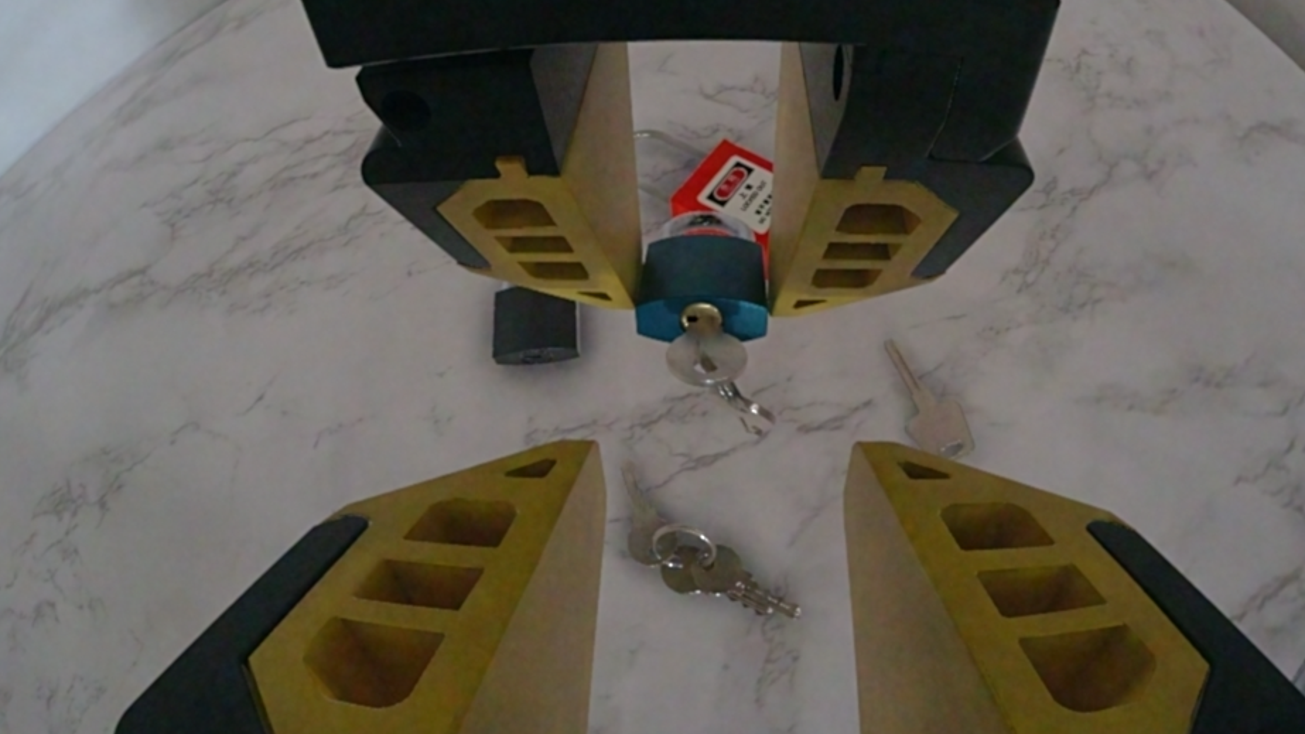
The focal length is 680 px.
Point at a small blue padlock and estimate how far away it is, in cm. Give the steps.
Position in the image: (685, 263)
Edges: (640, 278), (766, 276)
Apparent span = √((766 - 640)² + (278 - 276)²) = 126 px
Actual span ≈ 2.4 cm
Depth = focal length × actual span / apparent span = 680 × 2.4 / 126 = 13.0 cm
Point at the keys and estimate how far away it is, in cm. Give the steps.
Position in the image: (724, 365)
Edges: (684, 333), (767, 427)
Apparent span = √((767 - 684)² + (427 - 333)²) = 125 px
Actual span ≈ 2.3 cm
Depth = focal length × actual span / apparent span = 680 × 2.3 / 125 = 12.5 cm
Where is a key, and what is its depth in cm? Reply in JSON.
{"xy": [929, 430], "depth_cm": 23.4}
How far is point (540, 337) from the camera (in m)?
0.240
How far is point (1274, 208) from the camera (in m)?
0.281
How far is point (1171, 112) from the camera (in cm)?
30.9
